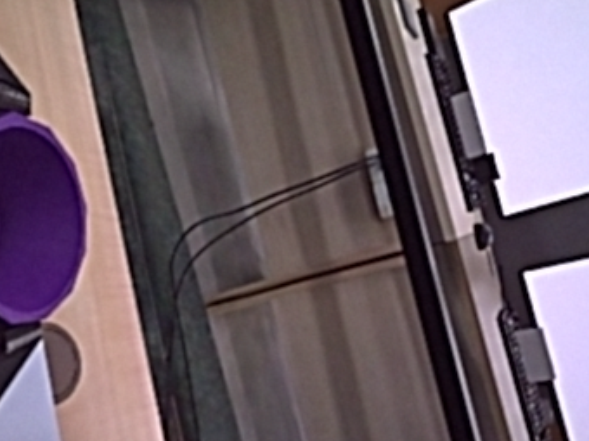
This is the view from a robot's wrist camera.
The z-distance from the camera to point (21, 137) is 14 centimetres.
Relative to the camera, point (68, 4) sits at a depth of 41 centimetres.
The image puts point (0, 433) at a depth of 22 centimetres.
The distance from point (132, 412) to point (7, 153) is 24 centimetres.
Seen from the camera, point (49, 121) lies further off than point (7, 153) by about 20 centimetres.
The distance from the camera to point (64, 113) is 37 centimetres.
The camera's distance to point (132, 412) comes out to 33 centimetres.
